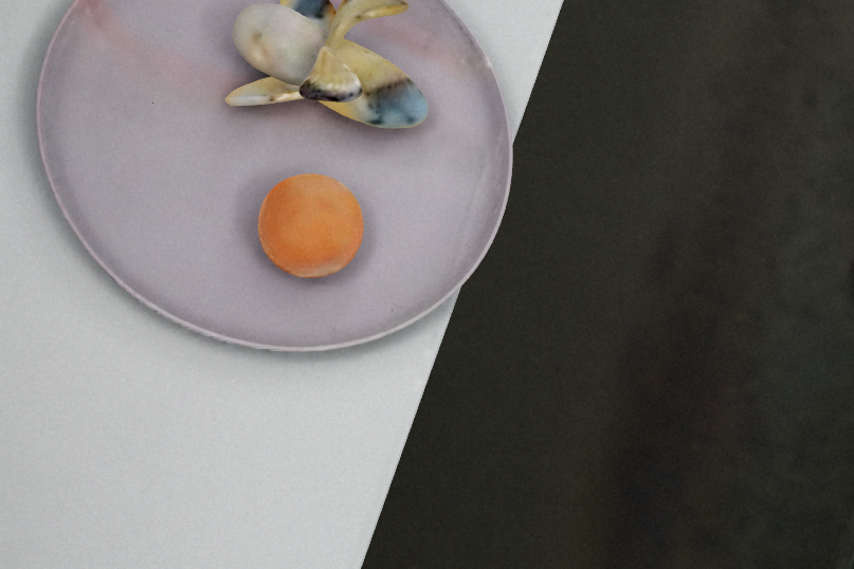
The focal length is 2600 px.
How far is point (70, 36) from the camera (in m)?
1.467
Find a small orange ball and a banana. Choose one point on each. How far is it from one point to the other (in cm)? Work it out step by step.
Small orange ball: at (304, 217), depth: about 142.4 cm
Banana: at (367, 83), depth: about 146.9 cm
Offset in the image plane: about 8.2 cm
Depth offset = 146.9 - 142.4 = 4.5 cm
Straight-line distance = sqrt(offset in the image plane^2 + depth offset^2) = sqrt(8.2^2 + 4.5^2) = 9.4 cm
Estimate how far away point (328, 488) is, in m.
1.412
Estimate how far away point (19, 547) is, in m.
1.352
